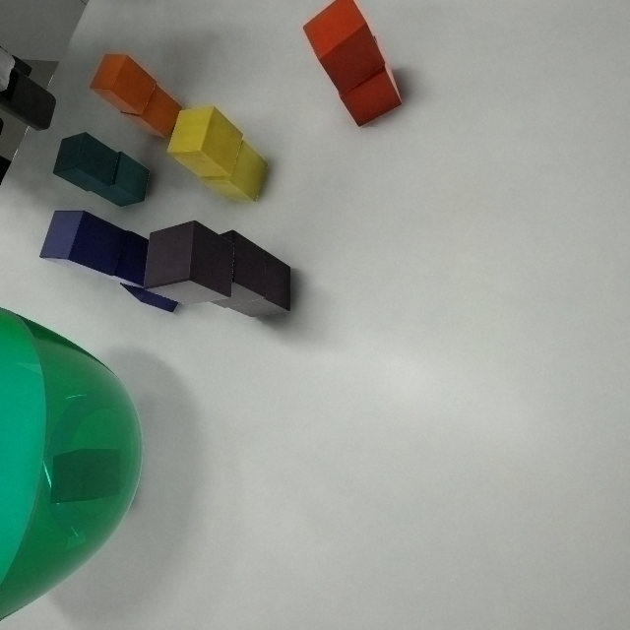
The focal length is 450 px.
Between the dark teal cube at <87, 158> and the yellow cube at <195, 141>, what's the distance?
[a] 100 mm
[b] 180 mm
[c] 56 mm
[a] 100 mm

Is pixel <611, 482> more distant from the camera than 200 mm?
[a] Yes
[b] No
[b] No

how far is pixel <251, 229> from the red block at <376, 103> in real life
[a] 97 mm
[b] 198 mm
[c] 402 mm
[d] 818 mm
[a] 97 mm

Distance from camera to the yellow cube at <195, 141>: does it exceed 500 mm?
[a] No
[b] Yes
[a] No

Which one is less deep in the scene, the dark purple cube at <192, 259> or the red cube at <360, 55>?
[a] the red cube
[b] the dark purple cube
[b] the dark purple cube

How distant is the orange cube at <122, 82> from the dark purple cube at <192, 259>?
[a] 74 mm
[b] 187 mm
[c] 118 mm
[b] 187 mm

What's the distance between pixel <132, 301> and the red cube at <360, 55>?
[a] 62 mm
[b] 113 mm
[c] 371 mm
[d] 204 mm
[d] 204 mm

